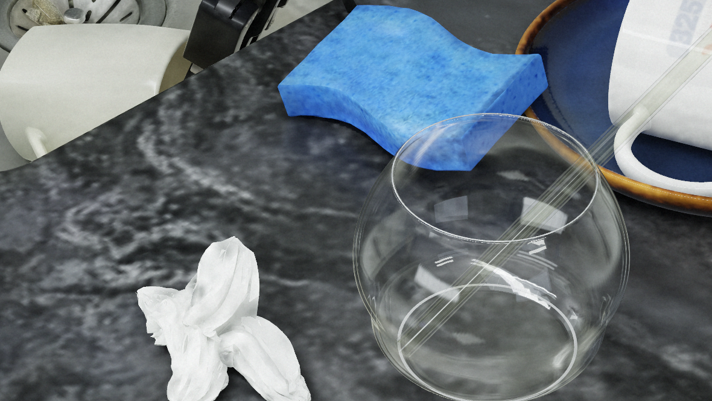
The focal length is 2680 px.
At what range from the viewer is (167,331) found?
1.202m

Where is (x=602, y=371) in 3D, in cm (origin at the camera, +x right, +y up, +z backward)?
(11.2, -7.7, -121.2)

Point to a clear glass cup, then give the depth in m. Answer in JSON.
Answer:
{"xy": [433, 324], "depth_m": 1.143}

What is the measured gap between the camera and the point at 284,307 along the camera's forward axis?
49.07 inches

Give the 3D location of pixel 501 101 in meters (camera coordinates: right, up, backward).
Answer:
(0.071, 0.048, -1.300)

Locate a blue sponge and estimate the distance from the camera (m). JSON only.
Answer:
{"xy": [399, 67], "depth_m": 1.332}

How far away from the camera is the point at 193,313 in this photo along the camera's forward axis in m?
1.193

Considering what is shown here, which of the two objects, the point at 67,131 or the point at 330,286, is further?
the point at 67,131

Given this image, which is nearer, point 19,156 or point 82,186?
point 82,186

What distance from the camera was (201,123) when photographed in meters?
1.356

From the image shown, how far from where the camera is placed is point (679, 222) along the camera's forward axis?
1.296 meters

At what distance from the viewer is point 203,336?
1.194 meters

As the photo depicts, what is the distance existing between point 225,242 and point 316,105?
16.0 cm

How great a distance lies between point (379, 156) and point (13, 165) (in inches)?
12.35

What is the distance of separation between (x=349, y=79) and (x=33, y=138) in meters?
0.262

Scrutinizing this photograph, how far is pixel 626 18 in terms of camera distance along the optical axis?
1291 mm

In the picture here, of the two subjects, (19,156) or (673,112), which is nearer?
(673,112)

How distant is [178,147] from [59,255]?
9.9 centimetres

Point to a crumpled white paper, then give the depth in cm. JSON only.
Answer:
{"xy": [211, 322], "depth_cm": 119.5}

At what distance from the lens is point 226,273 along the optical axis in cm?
120.3

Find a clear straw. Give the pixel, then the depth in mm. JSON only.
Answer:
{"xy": [648, 101], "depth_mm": 1141}
